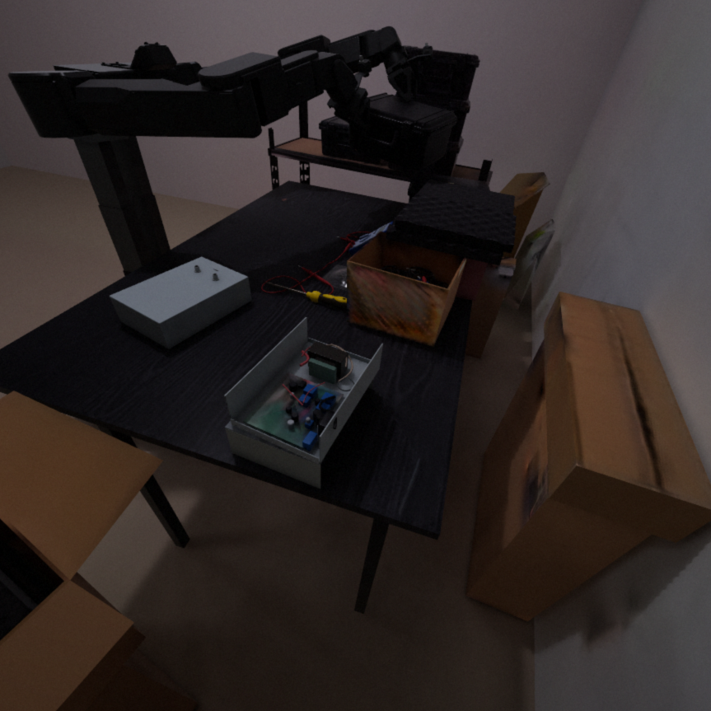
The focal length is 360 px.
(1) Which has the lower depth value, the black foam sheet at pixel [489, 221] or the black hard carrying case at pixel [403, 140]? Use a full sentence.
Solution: Comparing how far the black foam sheet at pixel [489, 221] and the black hard carrying case at pixel [403, 140] are from the camera, the nearer is the black foam sheet.
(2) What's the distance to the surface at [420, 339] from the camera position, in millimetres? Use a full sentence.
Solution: The distance between the camera and the surface at [420, 339] comes out to 738 millimetres.
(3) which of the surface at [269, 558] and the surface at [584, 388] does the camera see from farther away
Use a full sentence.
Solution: Between the surface at [269, 558] and the surface at [584, 388], the more distant from the lens is the surface at [269, 558].
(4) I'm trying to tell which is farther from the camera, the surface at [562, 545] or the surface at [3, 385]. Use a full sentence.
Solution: Of the surface at [562, 545] and the surface at [3, 385], the more remote from the camera is the surface at [562, 545].
